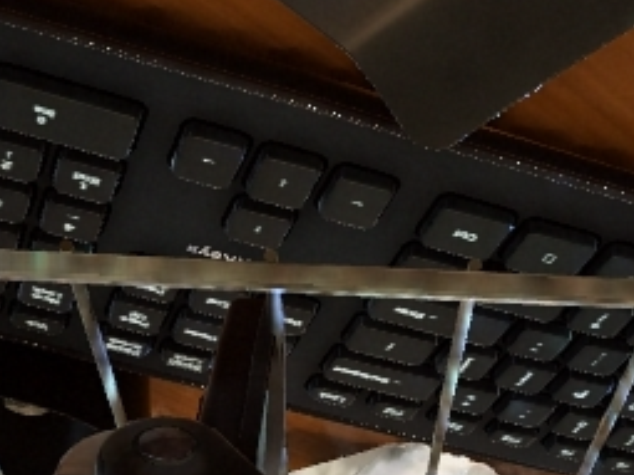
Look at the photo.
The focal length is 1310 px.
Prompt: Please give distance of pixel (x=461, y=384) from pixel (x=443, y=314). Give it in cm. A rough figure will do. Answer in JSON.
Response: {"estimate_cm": 4}

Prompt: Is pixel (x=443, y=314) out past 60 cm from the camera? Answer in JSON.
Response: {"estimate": false}

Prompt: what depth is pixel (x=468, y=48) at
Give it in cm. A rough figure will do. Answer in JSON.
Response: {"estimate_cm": 27}

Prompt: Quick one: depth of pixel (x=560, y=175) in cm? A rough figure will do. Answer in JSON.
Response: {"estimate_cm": 31}

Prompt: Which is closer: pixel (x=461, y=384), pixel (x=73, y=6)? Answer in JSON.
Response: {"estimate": "pixel (x=73, y=6)"}

